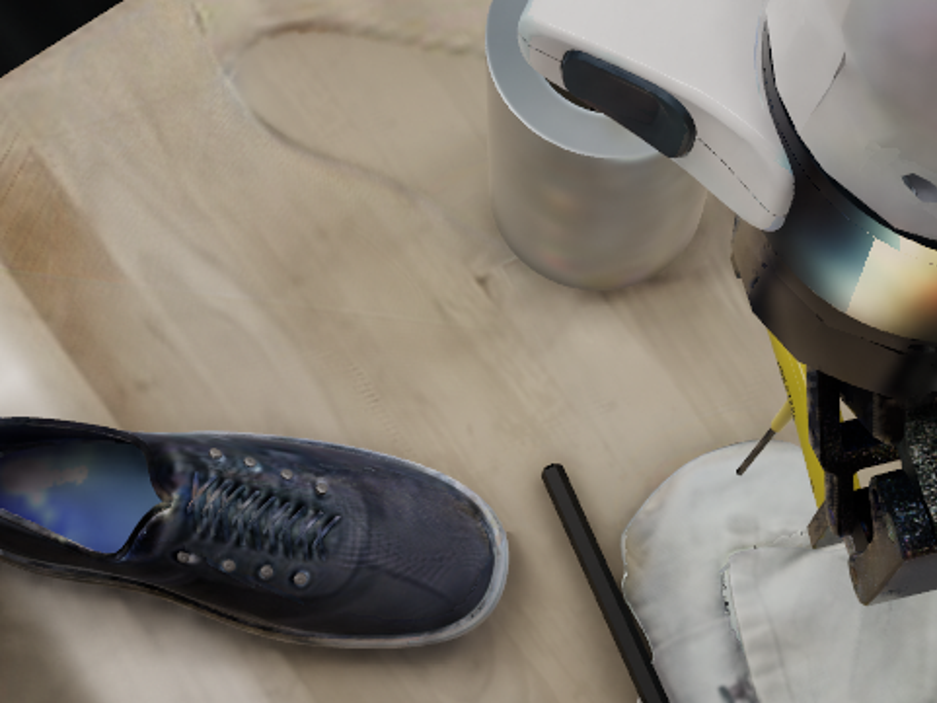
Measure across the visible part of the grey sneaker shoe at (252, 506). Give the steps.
True span ≈ 8.4 cm
Opposite edges: (237, 628), (261, 434)
Apparent span = √((261 - 237)² + (628 - 434)²) = 195 px
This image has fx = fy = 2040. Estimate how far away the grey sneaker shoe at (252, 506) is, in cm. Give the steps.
Distance from the camera = focal length × true span / apparent span = 2040 × 8.4 / 195 = 87.9 cm
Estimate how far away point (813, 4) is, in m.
0.350
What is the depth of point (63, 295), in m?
0.919
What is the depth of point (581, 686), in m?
0.887
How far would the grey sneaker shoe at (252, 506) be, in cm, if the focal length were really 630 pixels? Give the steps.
Distance from the camera = focal length × true span / apparent span = 630 × 8.4 / 195 = 27.1 cm
